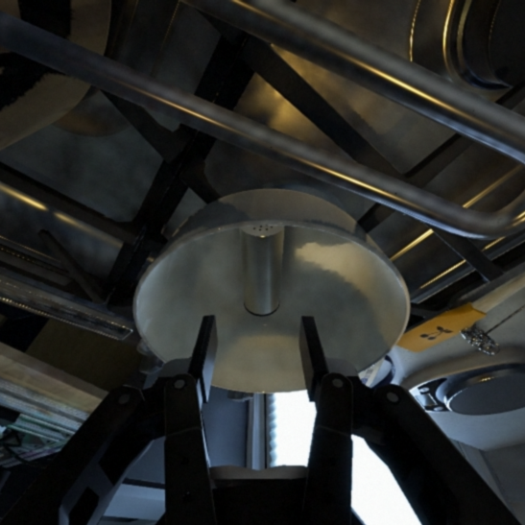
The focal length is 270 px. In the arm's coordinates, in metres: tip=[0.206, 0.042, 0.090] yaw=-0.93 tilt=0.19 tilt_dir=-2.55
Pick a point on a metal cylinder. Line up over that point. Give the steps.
Metal cylinder: pixel (261, 240)
Spot straight below the gripper: (259, 266)
Gap right in the picture ≈ 0.001 m
Gap up in the picture ≈ 0.022 m
Picture right, in the arm's axes = (cos(yaw), sin(yaw)) = (cos(-0.93), sin(-0.93)) = (0.598, -0.802)
Picture up, in the arm's axes = (-sin(yaw), cos(yaw)) = (0.802, 0.598)
Move = gap right × picture right + gap up × picture up = 0.001 × (0.598, -0.802) + 0.022 × (0.802, 0.598) = (0.018, 0.012) m
New position = tip + move = (0.206, 0.042) + (0.018, 0.012) = (0.224, 0.054) m
Distance to move = √(0.018² + 0.012²) = 0.022 m
Already lined up (within 0.02 m)? 0.022 ≥ 0.02, so no
